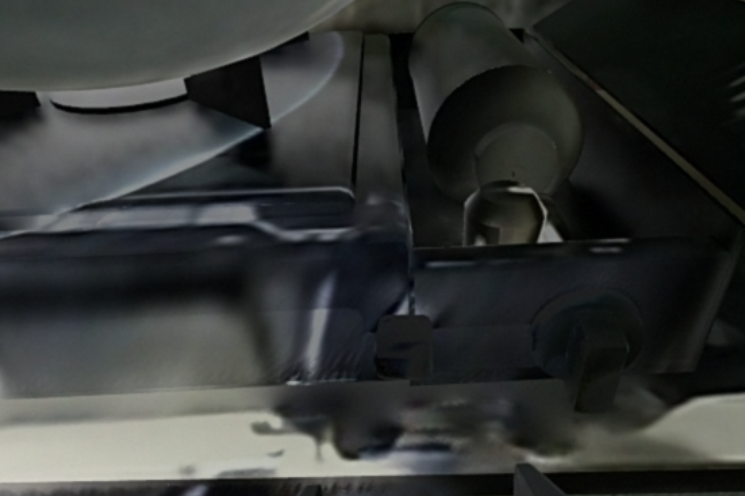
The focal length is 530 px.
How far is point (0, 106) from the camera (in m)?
0.212
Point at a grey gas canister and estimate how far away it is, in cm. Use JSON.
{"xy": [515, 131], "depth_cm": 20.0}
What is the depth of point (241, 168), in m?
0.166
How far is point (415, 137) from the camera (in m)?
0.325
